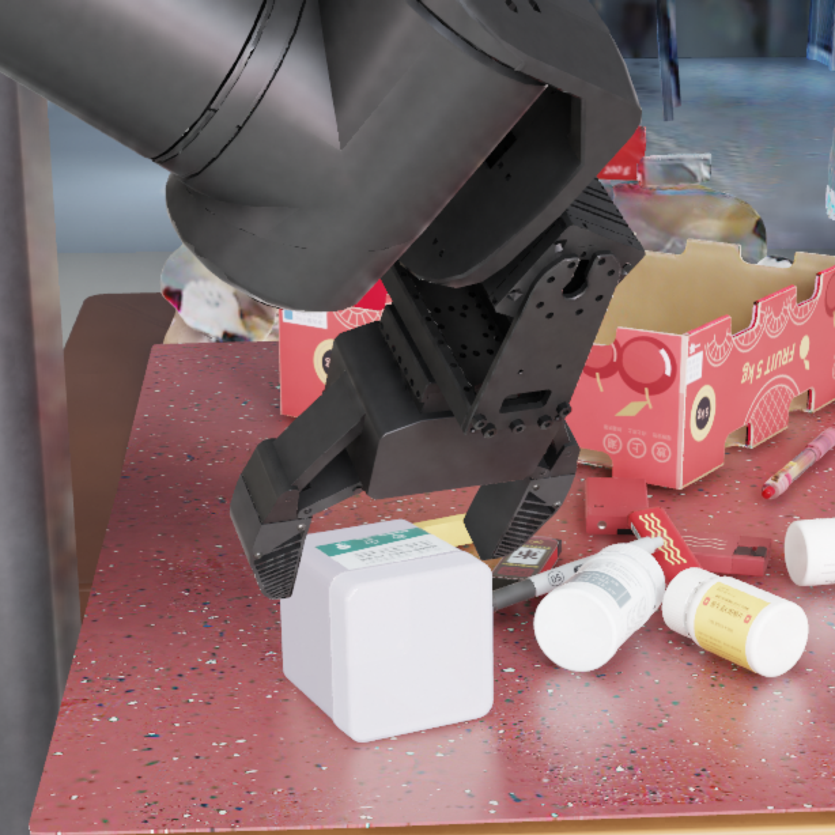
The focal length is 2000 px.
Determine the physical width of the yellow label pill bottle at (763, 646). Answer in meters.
0.036
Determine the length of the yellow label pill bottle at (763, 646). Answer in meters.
0.057
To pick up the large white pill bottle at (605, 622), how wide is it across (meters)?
0.039
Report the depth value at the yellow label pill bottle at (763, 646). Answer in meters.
0.906
